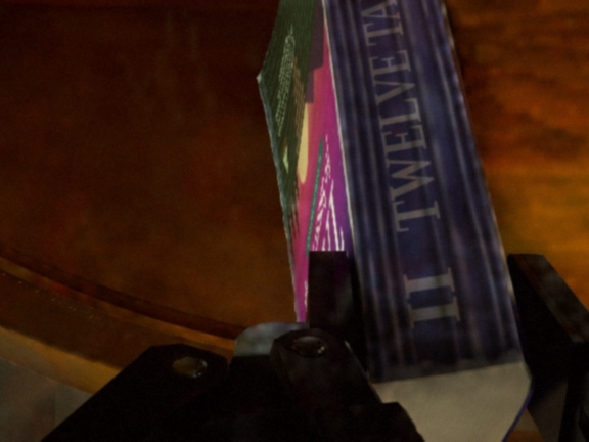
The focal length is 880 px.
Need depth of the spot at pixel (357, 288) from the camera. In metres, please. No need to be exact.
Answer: Approximately 0.16 metres.
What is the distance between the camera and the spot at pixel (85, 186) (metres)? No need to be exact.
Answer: Approximately 0.36 metres.
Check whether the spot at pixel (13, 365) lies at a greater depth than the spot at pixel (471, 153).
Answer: Yes.
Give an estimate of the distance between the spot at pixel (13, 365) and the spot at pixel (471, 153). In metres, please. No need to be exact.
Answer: Approximately 0.27 metres.
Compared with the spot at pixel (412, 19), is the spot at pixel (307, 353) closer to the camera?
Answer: Yes.
